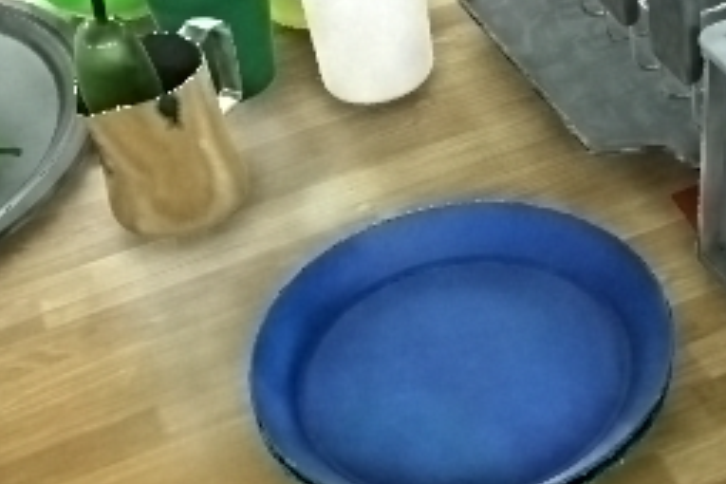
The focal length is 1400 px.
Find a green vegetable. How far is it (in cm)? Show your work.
Position in the image: (129, 81)
Edges: (74, 59), (139, 37)
Apparent size = √((139 − 74)² + (59 − 37)²) = 69 px
Physical size ≈ 3.2 cm
Distance from the camera = focal length × physical size ÷ apparent size = 1400 × 3.2 ÷ 69 = 64.9 cm
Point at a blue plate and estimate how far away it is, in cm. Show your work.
Position in the image: (562, 368)
Edges: (250, 357), (674, 357)
Apparent size = 674 − 250 = 424 px
Physical size ≈ 18.8 cm
Distance from the camera = focal length × physical size ÷ apparent size = 1400 × 18.8 ÷ 424 = 62.1 cm
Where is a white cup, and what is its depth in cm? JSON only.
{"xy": [374, 38], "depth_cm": 77.7}
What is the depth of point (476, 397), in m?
0.62
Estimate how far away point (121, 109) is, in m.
0.68
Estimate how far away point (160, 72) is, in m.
0.75
